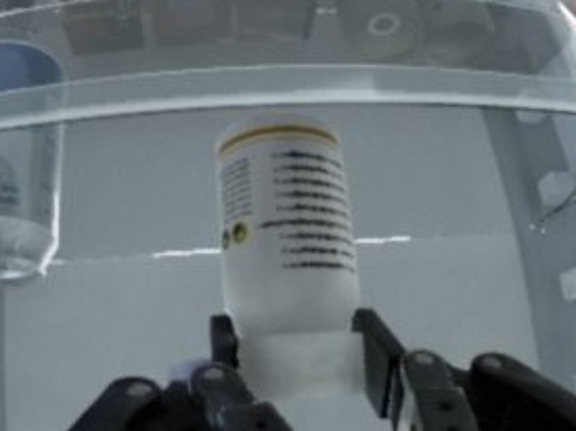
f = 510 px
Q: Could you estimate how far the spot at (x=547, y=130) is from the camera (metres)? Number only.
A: 0.318
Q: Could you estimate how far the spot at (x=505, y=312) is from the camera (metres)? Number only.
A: 0.314
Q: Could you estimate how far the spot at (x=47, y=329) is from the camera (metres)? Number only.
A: 0.274
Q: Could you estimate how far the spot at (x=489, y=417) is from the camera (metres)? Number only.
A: 0.120
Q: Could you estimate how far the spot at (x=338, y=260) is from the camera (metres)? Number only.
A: 0.152
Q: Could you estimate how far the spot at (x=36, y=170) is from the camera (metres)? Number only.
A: 0.214
